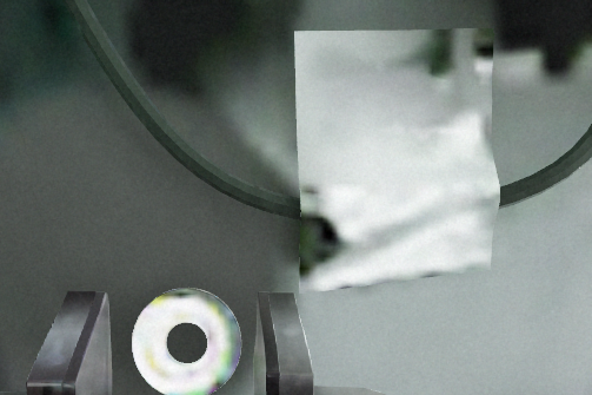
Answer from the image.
(1) Please find the distance between the washer and the gripper's fingertips. Answer in mm. Number only.
Solution: 11
(2) whats the distance to pixel (161,255) from the gripper fingers
Answer in mm. Number only.
Solution: 20
(3) To point my fingers straight at pixel (385,216), up or down in my image?
Solution: up
(4) Tell me the sideways offset of pixel (385,216) relative to the end effector. Answer in mm.
Solution: 39 right
